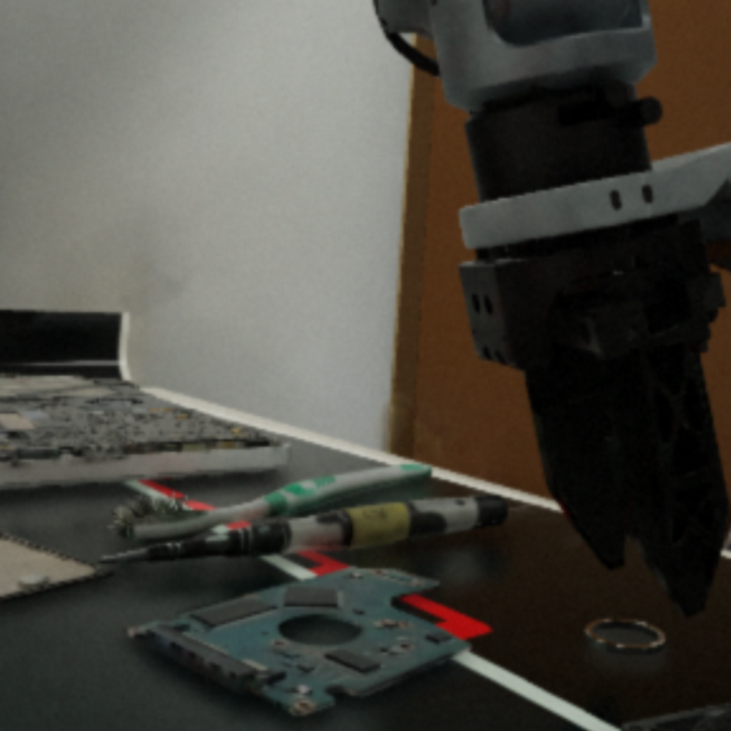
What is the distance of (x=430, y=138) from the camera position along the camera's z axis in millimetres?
1069

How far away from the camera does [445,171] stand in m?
1.09

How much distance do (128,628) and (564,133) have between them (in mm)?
182

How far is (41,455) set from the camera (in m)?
0.46

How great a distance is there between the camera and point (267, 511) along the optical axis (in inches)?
16.13

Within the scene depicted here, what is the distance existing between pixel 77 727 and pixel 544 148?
172mm

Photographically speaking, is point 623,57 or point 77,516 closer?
point 623,57

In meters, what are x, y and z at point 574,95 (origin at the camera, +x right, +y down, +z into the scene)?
(0.053, -0.069, 0.230)

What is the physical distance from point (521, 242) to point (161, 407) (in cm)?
40.2

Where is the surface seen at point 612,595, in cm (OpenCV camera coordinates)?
(8.7, 7.8, 33.2)

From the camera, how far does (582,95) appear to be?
0.23m

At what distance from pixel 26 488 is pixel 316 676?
254 mm

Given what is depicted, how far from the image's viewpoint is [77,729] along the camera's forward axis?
23.1 centimetres

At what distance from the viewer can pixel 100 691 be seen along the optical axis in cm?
25.1

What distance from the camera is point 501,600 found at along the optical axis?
0.33m

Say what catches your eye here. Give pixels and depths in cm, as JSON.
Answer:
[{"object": "opened laptop chassis", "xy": [41, 450], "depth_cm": 45.6}, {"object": "blue drive circuit board", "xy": [371, 663], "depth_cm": 26.0}, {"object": "silver hard drive case", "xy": [16, 569], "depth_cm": 34.0}]
